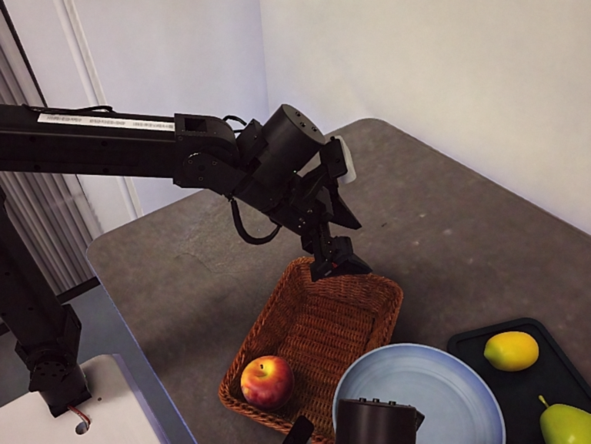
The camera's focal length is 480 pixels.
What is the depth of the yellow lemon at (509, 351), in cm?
65.8
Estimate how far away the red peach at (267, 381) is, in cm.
62.8
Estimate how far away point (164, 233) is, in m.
0.988
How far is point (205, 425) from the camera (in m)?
0.685
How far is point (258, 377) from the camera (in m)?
0.647
